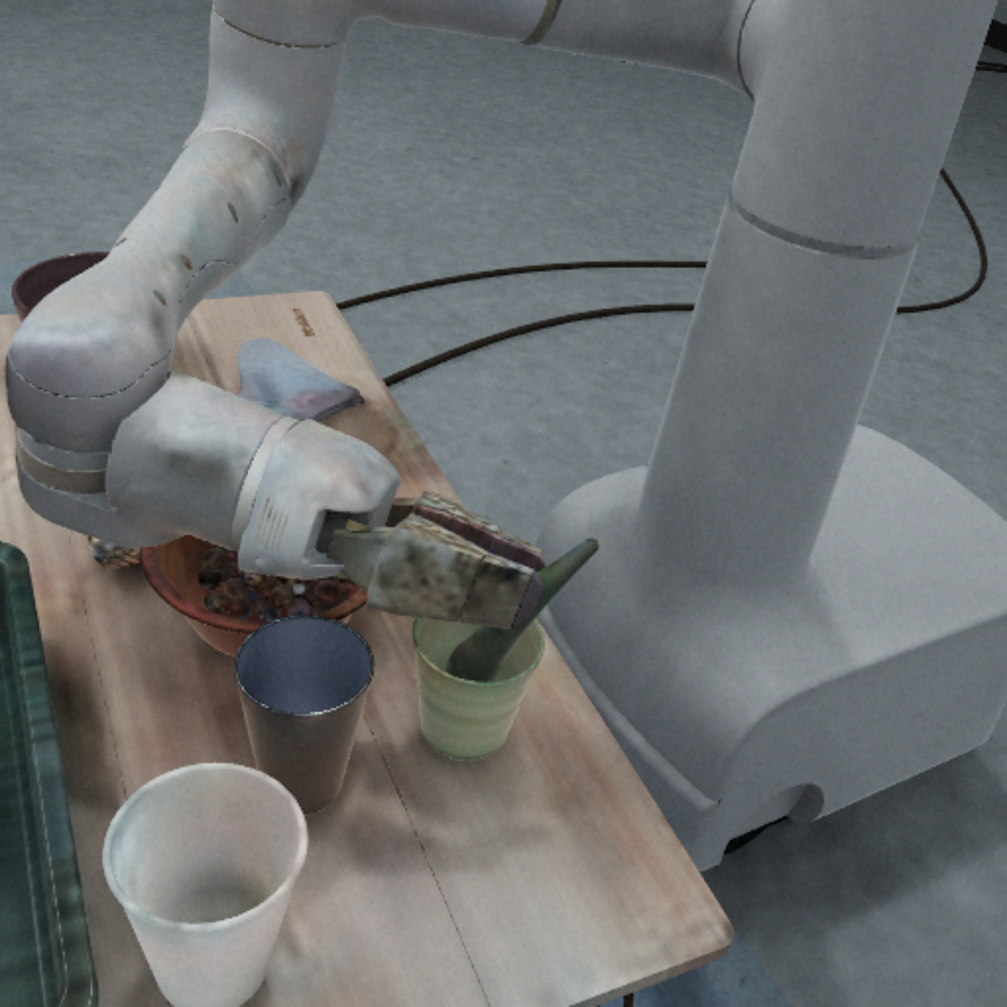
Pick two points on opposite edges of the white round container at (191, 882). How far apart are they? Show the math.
Actual span ≈ 10.9 cm
Opposite edges: (158, 985), (233, 765)
Span in pixels = √((233 - 158)² + (985 - 765)²) = 232 px
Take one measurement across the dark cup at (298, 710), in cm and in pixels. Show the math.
Actual span ≈ 6.8 cm
Opposite edges: (240, 694), (357, 727)
Span in pixels = √((357 - 240)² + (727 - 694)²) = 122 px
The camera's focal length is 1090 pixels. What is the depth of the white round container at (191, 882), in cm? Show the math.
Distance from the camera = focal length × actual span / span in pixels = 1090 × 10.9 / 232 = 51.2 cm
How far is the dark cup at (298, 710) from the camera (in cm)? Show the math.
Distance from the camera = focal length × actual span / span in pixels = 1090 × 6.8 / 122 = 60.8 cm
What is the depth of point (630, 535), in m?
1.09
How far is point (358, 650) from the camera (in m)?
0.62
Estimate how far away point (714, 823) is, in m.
1.05
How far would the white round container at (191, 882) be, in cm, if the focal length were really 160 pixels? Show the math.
Distance from the camera = focal length × actual span / span in pixels = 160 × 10.9 / 232 = 7.5 cm
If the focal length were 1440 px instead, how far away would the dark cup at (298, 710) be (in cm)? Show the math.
Distance from the camera = focal length × actual span / span in pixels = 1440 × 6.8 / 122 = 80.3 cm
